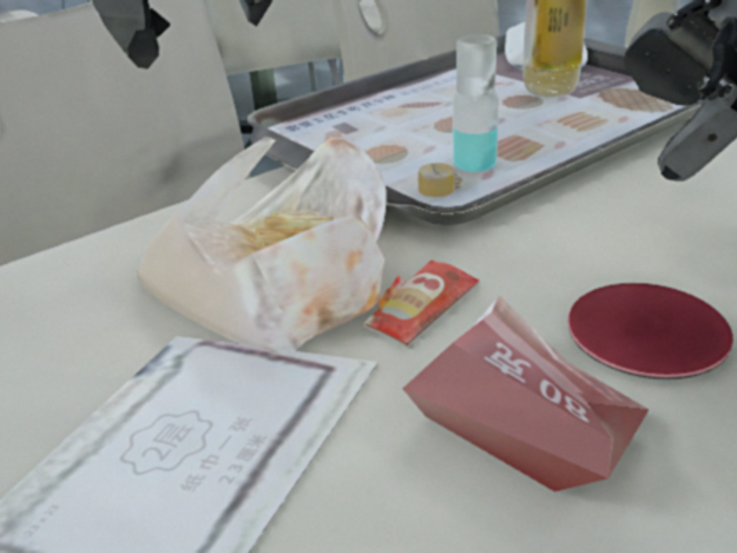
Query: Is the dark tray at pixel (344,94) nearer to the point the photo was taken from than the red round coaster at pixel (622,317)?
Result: no
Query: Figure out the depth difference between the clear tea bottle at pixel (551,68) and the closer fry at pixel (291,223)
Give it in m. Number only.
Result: 0.229
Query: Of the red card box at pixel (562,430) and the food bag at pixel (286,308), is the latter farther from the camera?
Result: yes
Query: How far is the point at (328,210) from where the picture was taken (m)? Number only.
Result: 0.542
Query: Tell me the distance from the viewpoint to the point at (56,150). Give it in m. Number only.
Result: 0.815
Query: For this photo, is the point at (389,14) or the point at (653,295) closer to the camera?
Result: point at (653,295)
